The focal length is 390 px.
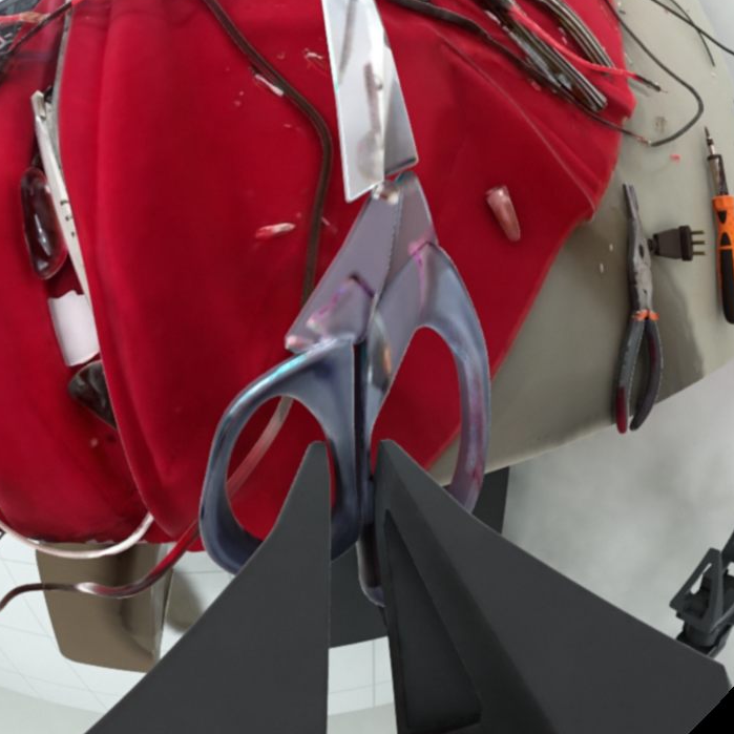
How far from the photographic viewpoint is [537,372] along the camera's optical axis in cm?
21.1

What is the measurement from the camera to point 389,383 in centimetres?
8.2

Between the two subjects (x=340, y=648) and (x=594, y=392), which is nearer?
(x=594, y=392)

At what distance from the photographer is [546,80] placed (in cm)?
17.0

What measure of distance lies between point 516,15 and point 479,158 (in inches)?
4.11

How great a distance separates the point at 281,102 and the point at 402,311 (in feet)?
0.438

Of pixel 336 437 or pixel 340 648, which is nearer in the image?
pixel 336 437

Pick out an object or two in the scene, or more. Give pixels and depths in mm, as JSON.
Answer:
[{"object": "scissors", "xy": [385, 286], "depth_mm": 79}, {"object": "orange handled screwdriver", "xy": [731, 261], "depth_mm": 236}]

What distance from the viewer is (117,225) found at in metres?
0.095

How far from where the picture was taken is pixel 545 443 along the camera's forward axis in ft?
0.739

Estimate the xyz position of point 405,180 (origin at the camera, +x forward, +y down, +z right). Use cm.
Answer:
(7.7, -4.0, 0.9)

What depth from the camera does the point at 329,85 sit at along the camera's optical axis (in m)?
0.148

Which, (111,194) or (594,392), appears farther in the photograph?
(594,392)

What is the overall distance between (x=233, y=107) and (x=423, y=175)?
9.5 centimetres

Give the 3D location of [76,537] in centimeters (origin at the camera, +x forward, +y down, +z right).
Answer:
(15.3, 9.9, -15.0)

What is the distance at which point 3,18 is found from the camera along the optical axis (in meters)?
0.063

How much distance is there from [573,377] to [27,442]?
289mm

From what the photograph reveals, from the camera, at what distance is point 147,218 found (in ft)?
0.320
